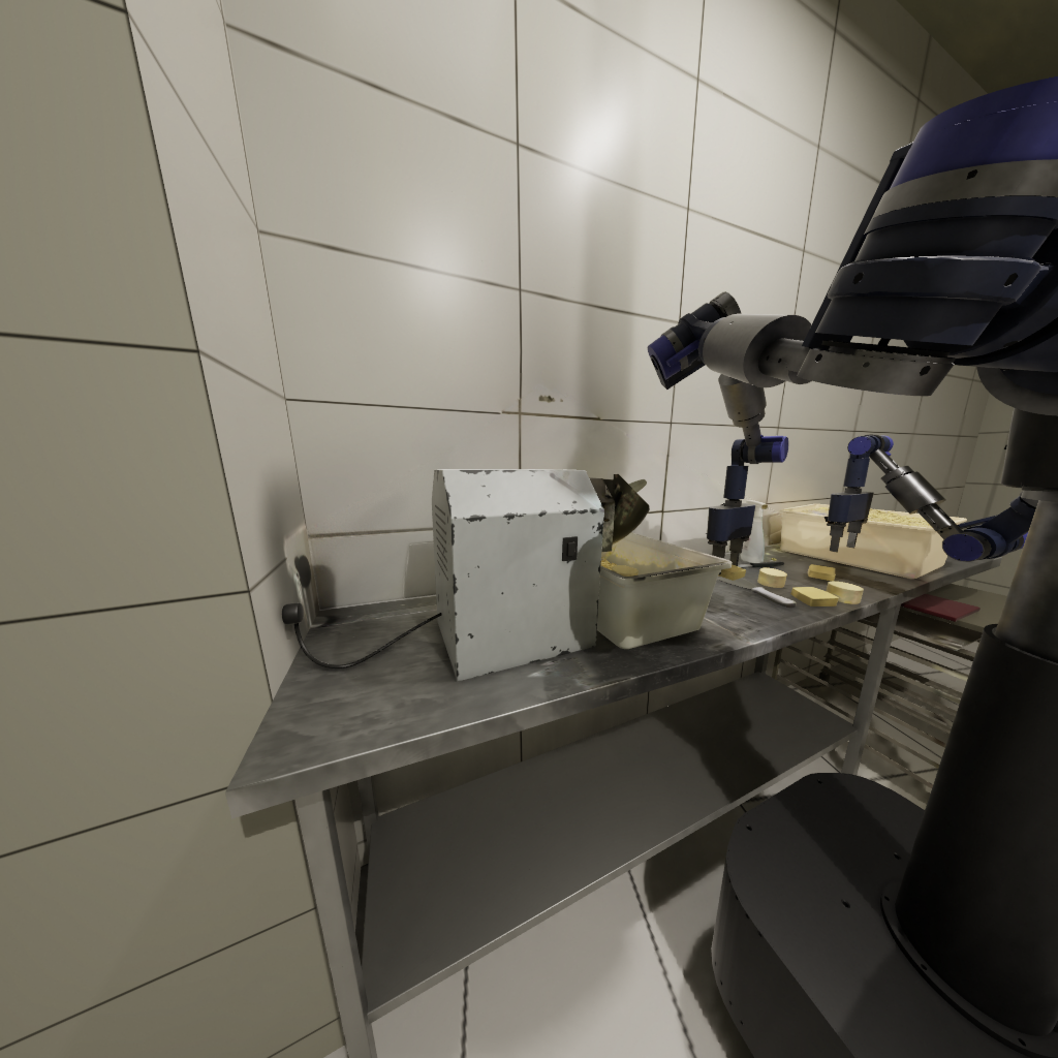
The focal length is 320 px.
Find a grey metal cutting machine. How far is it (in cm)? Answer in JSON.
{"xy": [529, 592], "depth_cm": 58.6}
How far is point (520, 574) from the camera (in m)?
0.571
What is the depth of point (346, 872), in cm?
82.9
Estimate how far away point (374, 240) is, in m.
0.720
